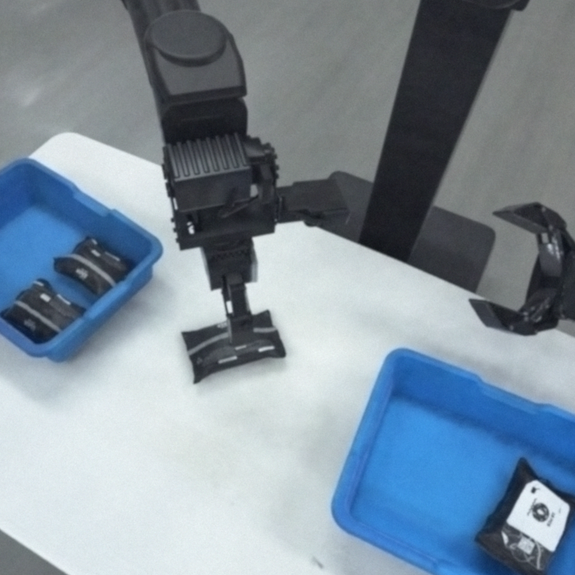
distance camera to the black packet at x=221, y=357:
68.5 cm
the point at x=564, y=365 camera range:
74.3 cm
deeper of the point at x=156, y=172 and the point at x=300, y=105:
the point at x=300, y=105
